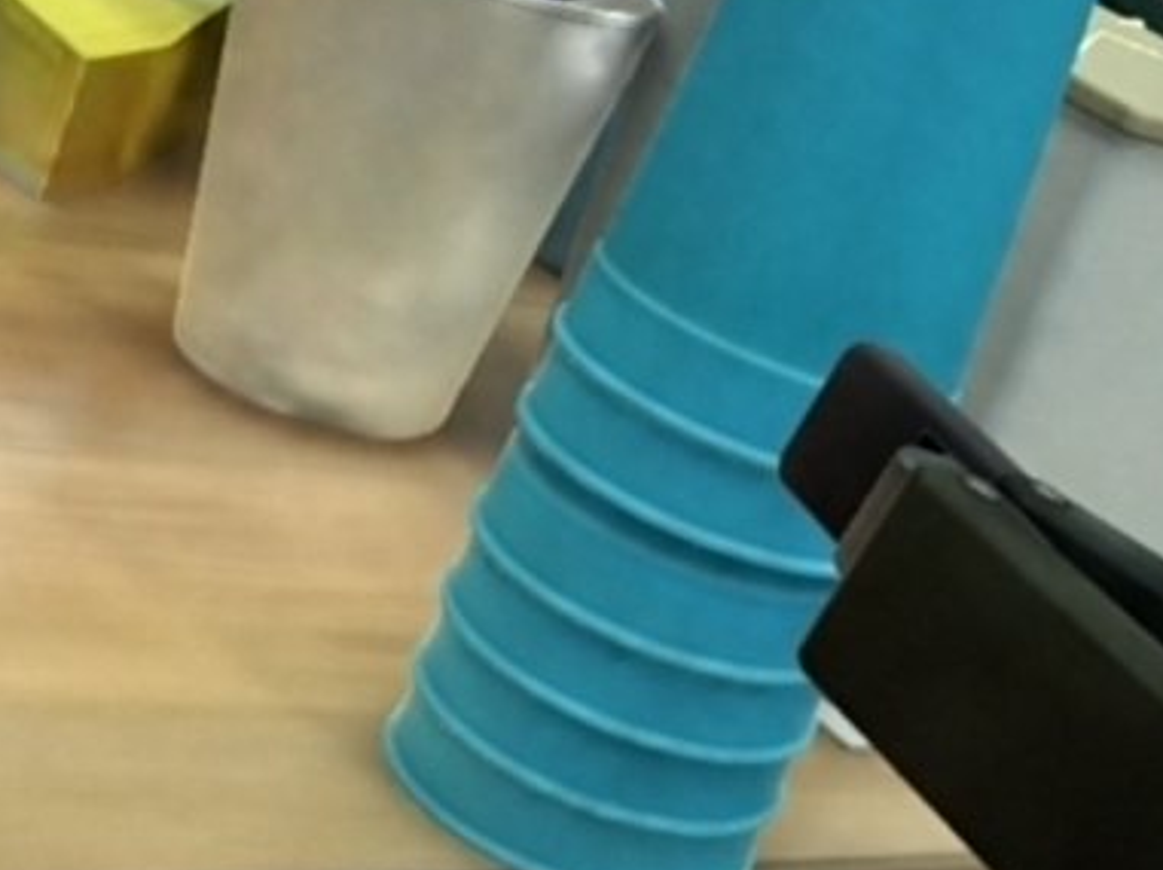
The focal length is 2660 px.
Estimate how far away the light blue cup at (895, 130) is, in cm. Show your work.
Actual size ≈ 6.2 cm
Edge pixels: (704, 33), (1026, 198)
Apparent size = √((1026 − 704)² + (198 − 33)²) = 362 px
Depth = focal length × actual size ÷ apparent size = 2660 × 6.2 ÷ 362 = 45.6 cm
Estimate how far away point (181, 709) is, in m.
0.484
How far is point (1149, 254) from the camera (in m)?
0.572
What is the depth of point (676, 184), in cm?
45.3
